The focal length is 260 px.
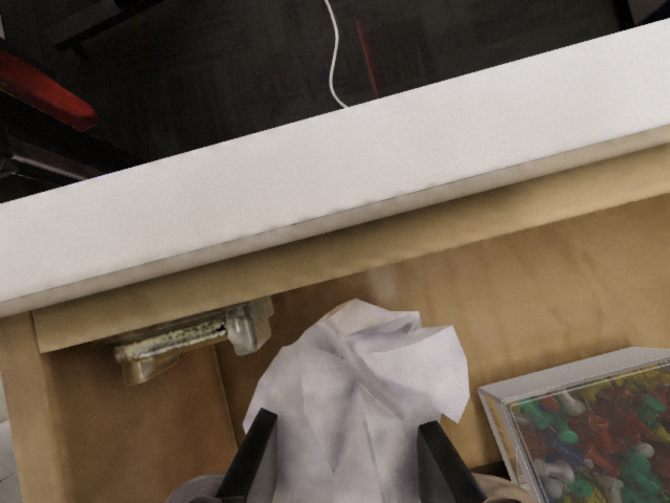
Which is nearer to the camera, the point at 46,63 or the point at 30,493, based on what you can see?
the point at 30,493

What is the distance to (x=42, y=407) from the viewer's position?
68mm

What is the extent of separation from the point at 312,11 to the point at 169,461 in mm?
1230

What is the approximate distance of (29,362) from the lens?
6.9 centimetres

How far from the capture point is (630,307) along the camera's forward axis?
0.476 ft

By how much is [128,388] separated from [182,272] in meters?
0.06

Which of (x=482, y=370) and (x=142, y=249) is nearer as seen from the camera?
(x=142, y=249)

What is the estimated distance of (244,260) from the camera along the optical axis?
0.225 feet

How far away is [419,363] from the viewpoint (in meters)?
0.07

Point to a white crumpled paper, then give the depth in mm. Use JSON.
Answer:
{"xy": [352, 361], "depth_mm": 85}

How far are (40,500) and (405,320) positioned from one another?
10.8 cm

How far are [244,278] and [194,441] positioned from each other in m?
0.10

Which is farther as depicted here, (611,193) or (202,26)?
(202,26)

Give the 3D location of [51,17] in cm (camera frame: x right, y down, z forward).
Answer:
(-103.3, -85.3, 94.0)

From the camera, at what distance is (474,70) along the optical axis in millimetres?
877

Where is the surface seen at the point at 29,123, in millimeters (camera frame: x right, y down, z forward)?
(-312, -131, 263)

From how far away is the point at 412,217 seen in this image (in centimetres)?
6.8

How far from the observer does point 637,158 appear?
0.219ft
